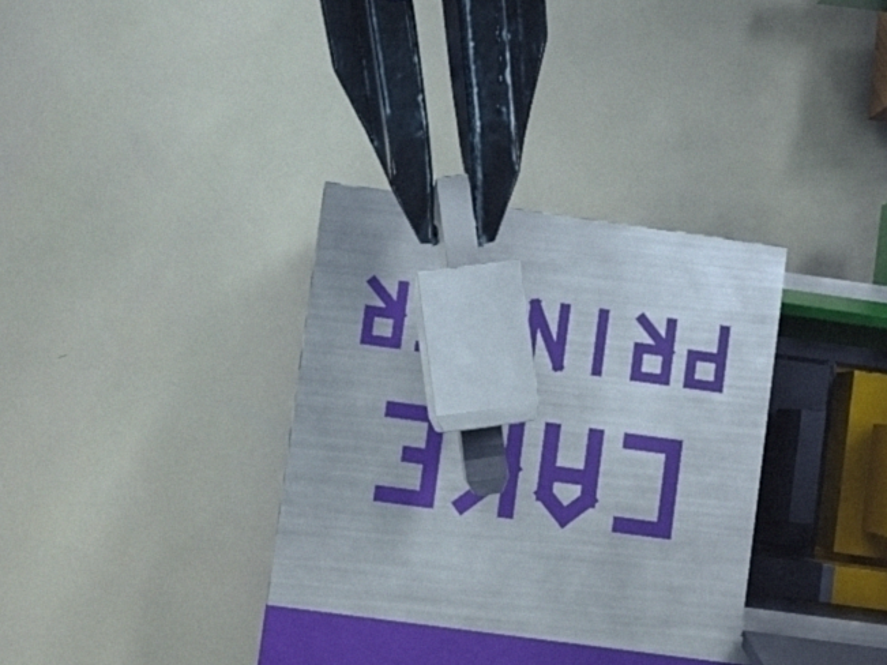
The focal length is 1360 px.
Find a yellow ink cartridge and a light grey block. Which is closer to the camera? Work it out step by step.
Yellow ink cartridge: pixel (863, 465), depth ≈ 32.8 cm
Light grey block: pixel (473, 401), depth ≈ 23.4 cm
Comparison: 23.4 < 32.8
Closer: light grey block
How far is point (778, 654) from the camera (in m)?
0.290
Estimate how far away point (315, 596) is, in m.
0.295
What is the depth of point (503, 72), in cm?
23.2
